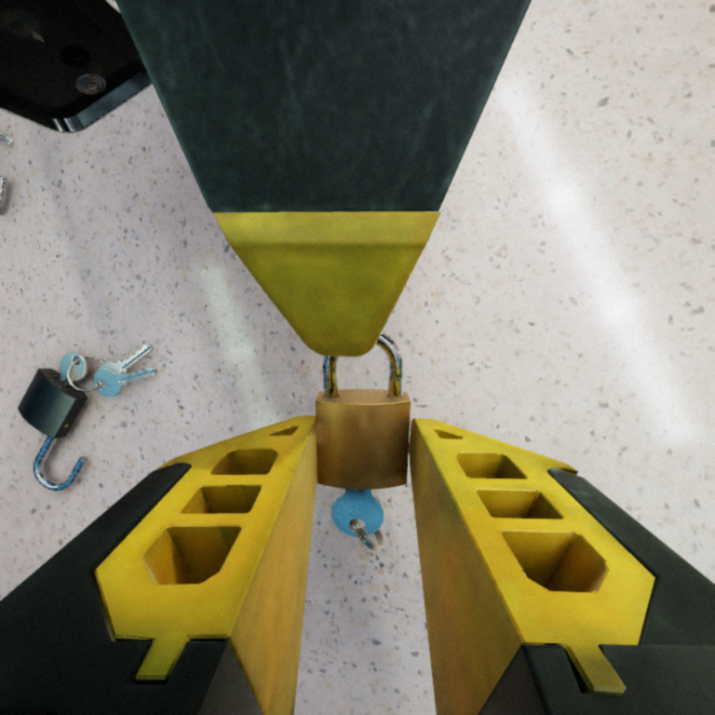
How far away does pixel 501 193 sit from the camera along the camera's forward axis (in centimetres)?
16.6

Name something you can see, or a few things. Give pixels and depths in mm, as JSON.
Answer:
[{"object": "brass padlock", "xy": [378, 440], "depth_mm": 89}, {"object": "black padlock", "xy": [66, 404], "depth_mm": 199}, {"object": "keys", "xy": [116, 378], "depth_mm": 201}]

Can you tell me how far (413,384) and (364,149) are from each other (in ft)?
0.43

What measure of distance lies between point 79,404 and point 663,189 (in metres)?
0.31

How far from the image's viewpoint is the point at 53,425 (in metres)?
0.20

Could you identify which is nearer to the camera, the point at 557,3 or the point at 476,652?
the point at 476,652

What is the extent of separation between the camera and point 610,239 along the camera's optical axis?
0.512ft

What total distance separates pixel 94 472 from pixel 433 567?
220 mm

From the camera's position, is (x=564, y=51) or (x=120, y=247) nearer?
(x=564, y=51)

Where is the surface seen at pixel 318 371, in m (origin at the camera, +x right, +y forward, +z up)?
(-0.020, 0.182, -0.007)

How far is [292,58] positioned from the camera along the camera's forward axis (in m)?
0.05

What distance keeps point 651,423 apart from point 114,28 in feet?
0.73

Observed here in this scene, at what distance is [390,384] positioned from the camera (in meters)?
0.09

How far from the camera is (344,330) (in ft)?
0.25

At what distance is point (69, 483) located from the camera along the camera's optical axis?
0.674ft

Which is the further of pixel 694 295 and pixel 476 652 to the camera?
pixel 694 295

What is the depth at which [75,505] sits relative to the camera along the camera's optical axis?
0.21 metres

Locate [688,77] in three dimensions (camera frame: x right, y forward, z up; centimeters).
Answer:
(14.2, 15.1, 12.0)
